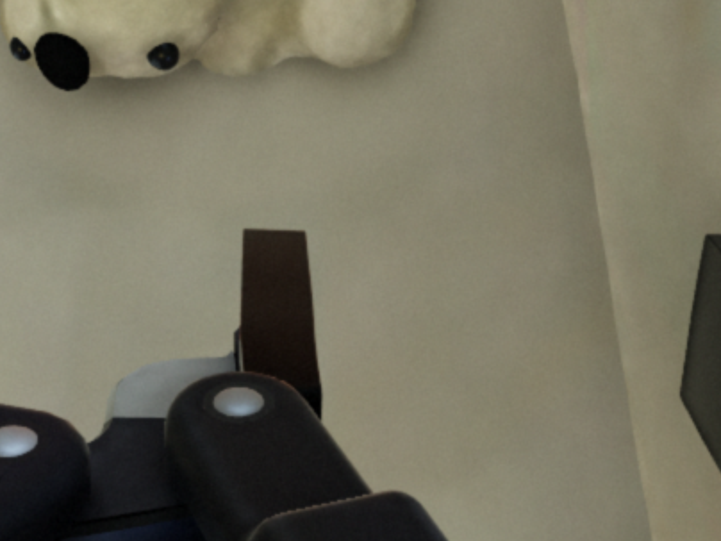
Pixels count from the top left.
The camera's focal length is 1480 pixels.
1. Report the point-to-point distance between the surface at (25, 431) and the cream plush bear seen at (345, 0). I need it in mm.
236 mm
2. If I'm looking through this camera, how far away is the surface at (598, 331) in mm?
335 mm
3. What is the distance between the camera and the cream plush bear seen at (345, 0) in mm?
338 mm
